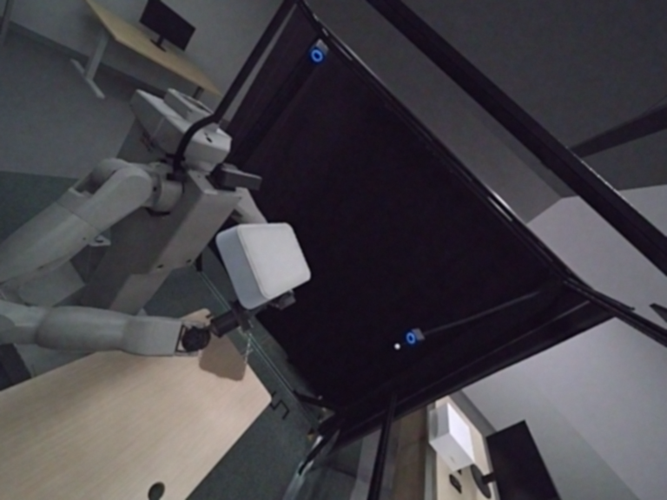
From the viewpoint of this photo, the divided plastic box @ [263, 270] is 0.72 metres away.
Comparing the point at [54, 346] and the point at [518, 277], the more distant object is the point at [518, 277].
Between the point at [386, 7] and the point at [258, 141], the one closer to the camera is the point at [386, 7].
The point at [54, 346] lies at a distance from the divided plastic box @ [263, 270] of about 0.49 metres.
